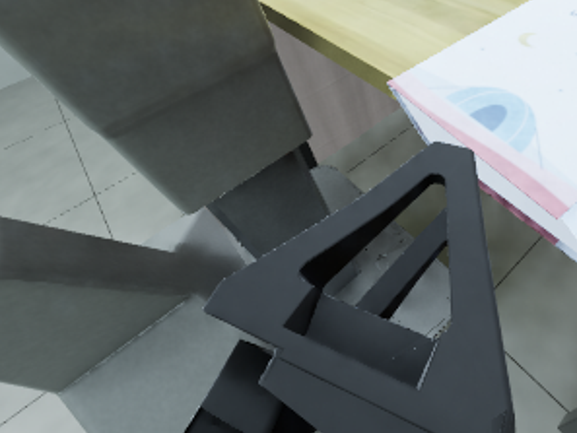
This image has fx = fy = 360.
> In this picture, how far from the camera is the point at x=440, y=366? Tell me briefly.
6.4 centimetres or so.
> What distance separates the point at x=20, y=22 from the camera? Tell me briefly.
Around 26.3 centimetres.
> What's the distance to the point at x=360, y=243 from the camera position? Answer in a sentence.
I'd say 10.0 centimetres.
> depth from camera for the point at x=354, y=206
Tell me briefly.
Roughly 10.0 centimetres.
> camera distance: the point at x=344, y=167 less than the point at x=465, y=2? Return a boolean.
false
